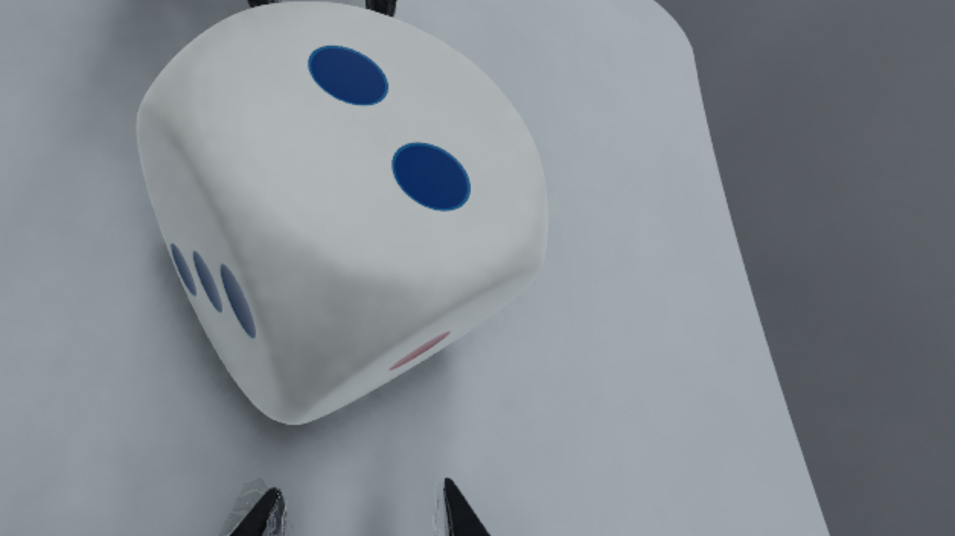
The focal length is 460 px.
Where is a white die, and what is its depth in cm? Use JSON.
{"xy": [407, 194], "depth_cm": 9.1}
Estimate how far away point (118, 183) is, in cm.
15.4
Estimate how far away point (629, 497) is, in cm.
18.4
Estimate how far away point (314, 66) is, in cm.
9.7
